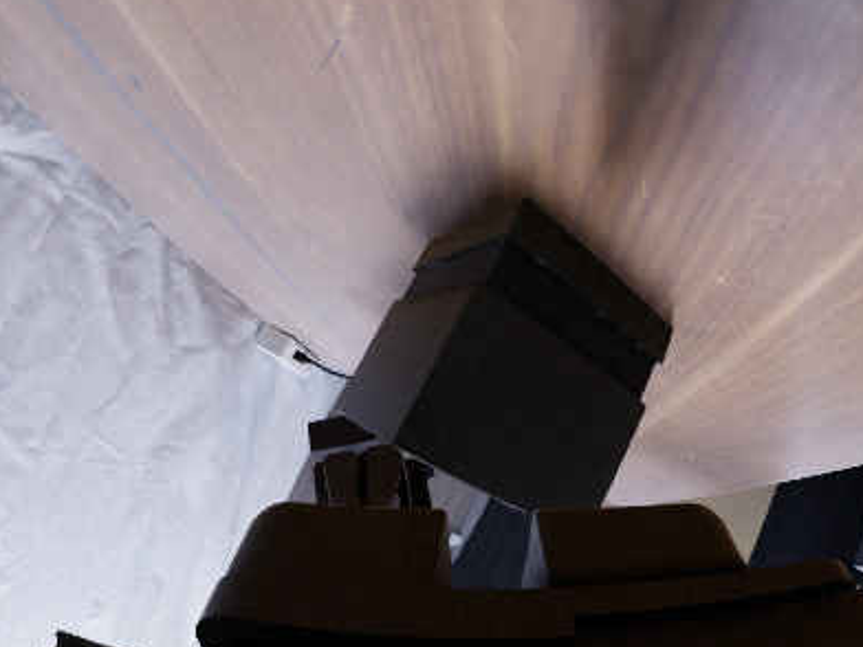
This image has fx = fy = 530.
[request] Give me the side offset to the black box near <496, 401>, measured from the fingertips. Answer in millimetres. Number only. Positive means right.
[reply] +5
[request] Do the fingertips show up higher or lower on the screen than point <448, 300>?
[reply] lower
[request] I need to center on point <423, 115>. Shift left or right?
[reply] left
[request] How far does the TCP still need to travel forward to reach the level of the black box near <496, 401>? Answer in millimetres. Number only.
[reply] 42
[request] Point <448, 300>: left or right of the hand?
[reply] left
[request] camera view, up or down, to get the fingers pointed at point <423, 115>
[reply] up
